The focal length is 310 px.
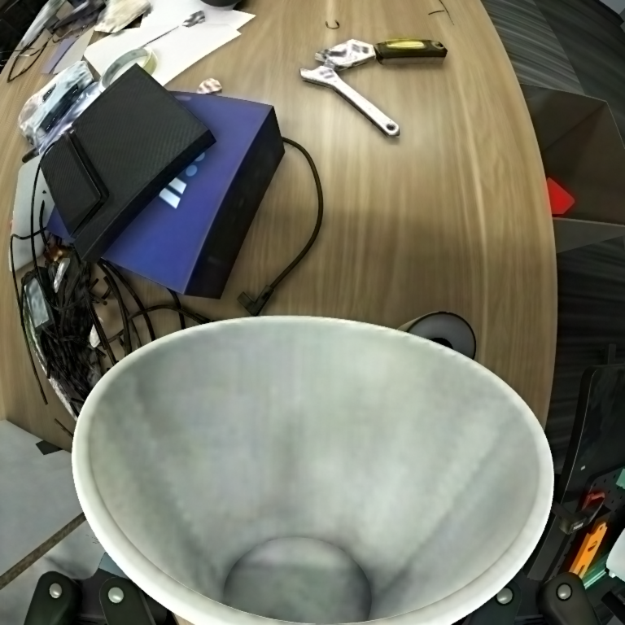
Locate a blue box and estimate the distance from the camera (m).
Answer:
[211,220], 0.212 m

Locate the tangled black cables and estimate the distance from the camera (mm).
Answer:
[72,321], 288 mm

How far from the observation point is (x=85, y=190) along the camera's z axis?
0.20 meters

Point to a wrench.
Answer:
(417,49)

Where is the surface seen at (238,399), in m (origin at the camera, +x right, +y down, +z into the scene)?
(-0.024, 0.028, 0.093)

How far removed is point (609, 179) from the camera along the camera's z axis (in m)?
0.54

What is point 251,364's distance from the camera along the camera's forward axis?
0.09 m

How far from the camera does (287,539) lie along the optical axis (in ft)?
0.37

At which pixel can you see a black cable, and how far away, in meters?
(255, 308), 0.284 meters

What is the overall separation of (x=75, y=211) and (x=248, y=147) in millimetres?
161

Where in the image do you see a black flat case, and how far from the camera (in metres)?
(137, 113), 0.197 metres

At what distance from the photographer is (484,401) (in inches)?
2.57

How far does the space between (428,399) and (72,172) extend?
32.0 centimetres

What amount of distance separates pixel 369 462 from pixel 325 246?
0.743 feet

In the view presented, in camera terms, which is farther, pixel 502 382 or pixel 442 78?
pixel 442 78

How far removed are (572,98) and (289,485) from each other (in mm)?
1058

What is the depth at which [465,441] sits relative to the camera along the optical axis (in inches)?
2.69

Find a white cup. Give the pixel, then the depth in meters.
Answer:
[263, 513], 0.106 meters

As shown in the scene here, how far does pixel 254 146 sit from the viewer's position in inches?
8.57

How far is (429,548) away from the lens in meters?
0.06

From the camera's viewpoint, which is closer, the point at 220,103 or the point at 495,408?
the point at 495,408

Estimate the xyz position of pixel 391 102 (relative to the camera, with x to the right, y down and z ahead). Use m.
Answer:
(0.092, -0.247, 0.292)

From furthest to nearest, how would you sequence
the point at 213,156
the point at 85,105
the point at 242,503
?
the point at 85,105, the point at 213,156, the point at 242,503
